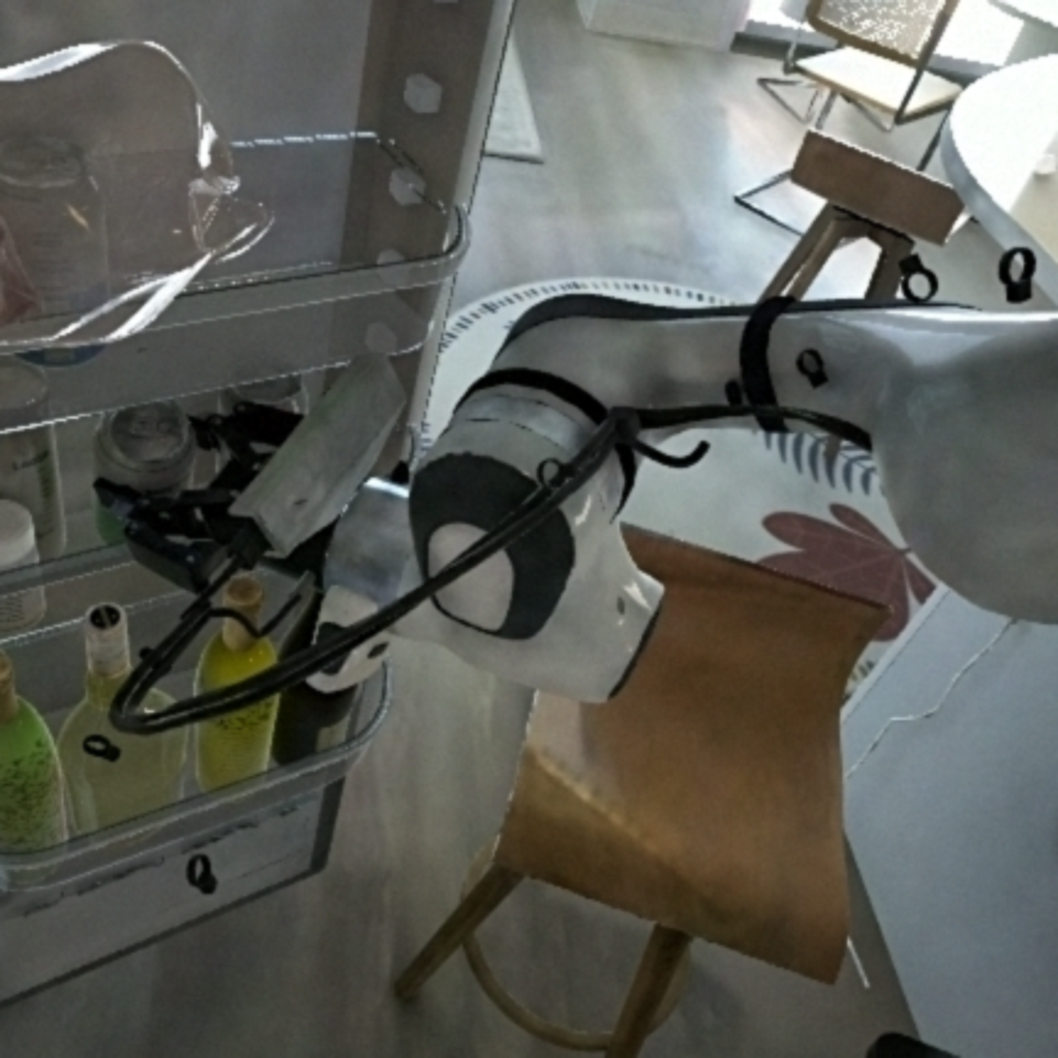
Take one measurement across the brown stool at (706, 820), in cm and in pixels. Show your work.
True size ≈ 34.1 cm
Edges: (518, 761), (844, 864)
Apparent size = √((844 − 518)² + (864 − 761)²) = 342 px
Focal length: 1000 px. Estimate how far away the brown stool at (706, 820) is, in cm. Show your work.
Depth = focal length × true size / apparent size = 1000 × 34.1 / 342 = 99.7 cm
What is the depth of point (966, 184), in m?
1.542
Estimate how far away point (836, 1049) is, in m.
1.471
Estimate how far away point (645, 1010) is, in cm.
115.7
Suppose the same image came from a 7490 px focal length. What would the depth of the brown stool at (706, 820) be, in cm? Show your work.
Depth = focal length × true size / apparent size = 7490 × 34.1 / 342 = 746.8 cm
